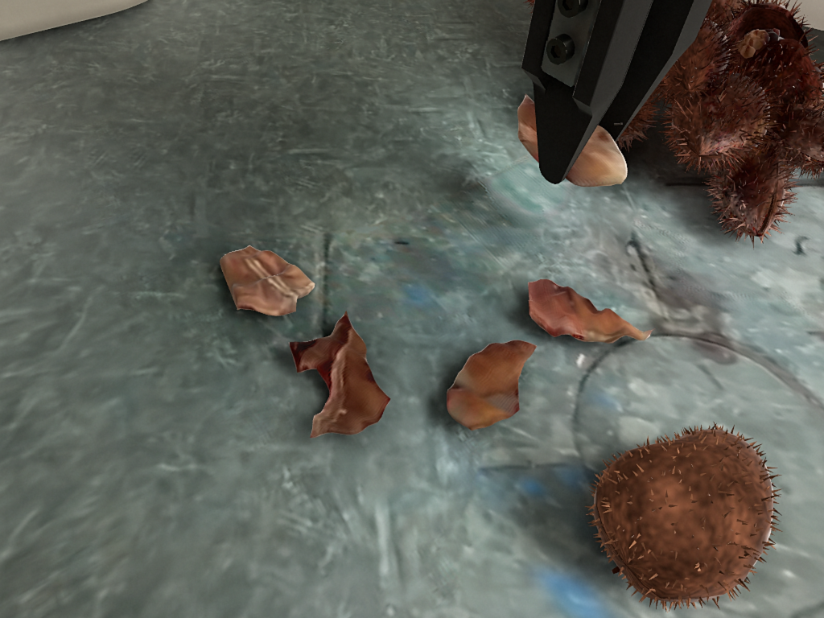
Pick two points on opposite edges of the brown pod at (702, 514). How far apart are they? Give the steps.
Real size ≈ 3.5 cm
Edges: (606, 531), (777, 502)
Size in the image = √((777 − 606)² + (531 − 502)²) = 173 px
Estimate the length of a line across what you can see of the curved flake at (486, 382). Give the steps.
Real size ≈ 1.6 cm
Edges: (457, 375), (518, 391)
Size in the image = √((518 − 457)² + (391 − 375)²) = 63 px
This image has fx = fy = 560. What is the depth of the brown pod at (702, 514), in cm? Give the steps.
Depth = focal length × real size / size in the image = 560 × 3.5 / 173 = 11.3 cm
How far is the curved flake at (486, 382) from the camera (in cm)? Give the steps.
Depth = focal length × real size / size in the image = 560 × 1.6 / 63 = 14.2 cm
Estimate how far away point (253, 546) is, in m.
0.123
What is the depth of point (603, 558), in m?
0.126
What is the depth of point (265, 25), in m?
0.250
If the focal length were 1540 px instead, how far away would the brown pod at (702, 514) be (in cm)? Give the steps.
Depth = focal length × real size / size in the image = 1540 × 3.5 / 173 = 31.2 cm
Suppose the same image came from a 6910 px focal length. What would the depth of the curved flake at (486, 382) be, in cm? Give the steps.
Depth = focal length × real size / size in the image = 6910 × 1.6 / 63 = 175.5 cm
